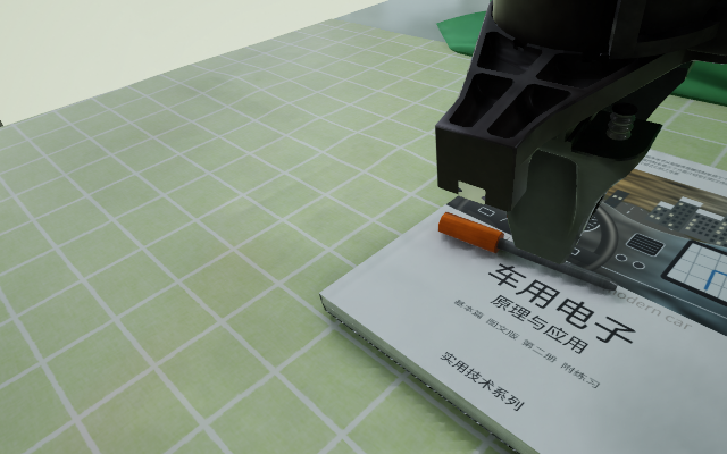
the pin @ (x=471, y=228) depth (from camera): 10.8 inches
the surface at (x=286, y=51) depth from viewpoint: 24.0 inches
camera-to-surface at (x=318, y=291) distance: 11.4 inches
